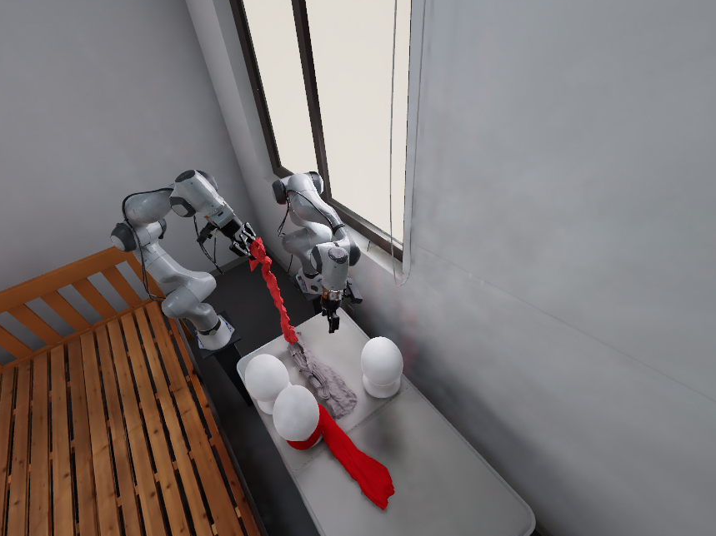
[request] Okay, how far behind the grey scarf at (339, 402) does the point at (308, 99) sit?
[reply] 0.27 meters.
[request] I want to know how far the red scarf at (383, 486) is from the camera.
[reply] 1.14 meters.
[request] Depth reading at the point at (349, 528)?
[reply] 1.06 meters.
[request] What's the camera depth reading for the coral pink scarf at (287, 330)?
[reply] 1.51 meters.
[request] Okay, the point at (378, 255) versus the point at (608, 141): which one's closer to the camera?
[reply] The point at (608, 141).
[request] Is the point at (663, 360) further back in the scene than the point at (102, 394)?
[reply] Nope.
